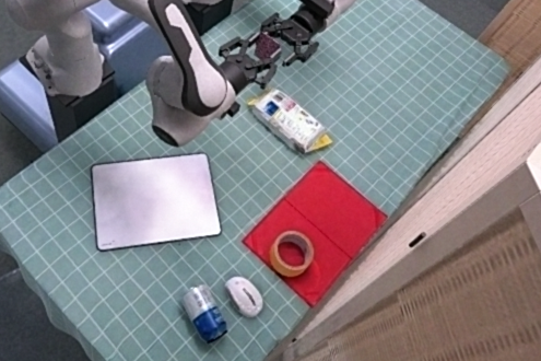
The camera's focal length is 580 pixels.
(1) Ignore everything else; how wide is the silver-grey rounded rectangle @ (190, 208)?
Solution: About 1.0 feet across.
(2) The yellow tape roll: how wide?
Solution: 0.3 feet, roughly.
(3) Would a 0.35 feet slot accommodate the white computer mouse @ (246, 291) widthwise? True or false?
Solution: True
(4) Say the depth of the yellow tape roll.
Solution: Depth: 4.5 feet.
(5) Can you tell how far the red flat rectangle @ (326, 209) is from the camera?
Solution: It's 4.8 feet away.
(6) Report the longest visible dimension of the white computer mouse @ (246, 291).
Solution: 0.3 feet end to end.
